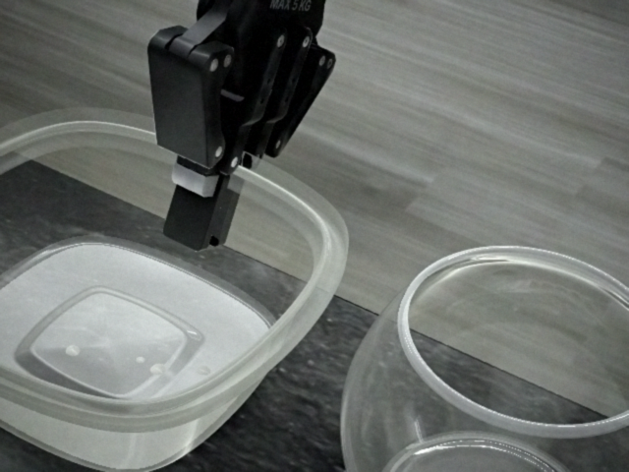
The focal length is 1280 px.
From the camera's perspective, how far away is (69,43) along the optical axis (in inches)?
95.57

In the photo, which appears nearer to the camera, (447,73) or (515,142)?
(515,142)

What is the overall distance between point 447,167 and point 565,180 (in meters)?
0.204

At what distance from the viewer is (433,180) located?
217.0cm

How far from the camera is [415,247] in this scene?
79.60 inches

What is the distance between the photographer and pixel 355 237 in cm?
202.9

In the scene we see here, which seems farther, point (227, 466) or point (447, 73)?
point (447, 73)

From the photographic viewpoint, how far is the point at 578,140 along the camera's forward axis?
7.559 feet

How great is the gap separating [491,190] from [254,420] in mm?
1673

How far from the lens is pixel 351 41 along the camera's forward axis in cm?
251.9

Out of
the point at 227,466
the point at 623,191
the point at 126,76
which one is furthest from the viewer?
the point at 126,76

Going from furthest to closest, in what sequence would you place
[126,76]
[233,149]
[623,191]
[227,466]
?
[126,76], [623,191], [233,149], [227,466]

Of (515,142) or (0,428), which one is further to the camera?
(515,142)

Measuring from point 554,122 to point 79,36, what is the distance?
91.6 centimetres

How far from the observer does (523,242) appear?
205.4cm

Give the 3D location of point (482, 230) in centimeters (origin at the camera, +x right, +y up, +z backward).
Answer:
(27.2, 0.9, -207.0)

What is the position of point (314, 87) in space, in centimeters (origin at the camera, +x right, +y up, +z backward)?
(0.0, 7.0, -60.0)

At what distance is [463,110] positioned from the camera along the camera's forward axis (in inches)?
92.58

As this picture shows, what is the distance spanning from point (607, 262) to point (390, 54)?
2.248 ft

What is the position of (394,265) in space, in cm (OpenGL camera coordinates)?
(12.4, -4.5, -198.3)

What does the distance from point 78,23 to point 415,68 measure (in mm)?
663

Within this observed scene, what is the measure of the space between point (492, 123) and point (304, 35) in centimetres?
180.3

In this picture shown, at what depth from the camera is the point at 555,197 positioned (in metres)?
2.159
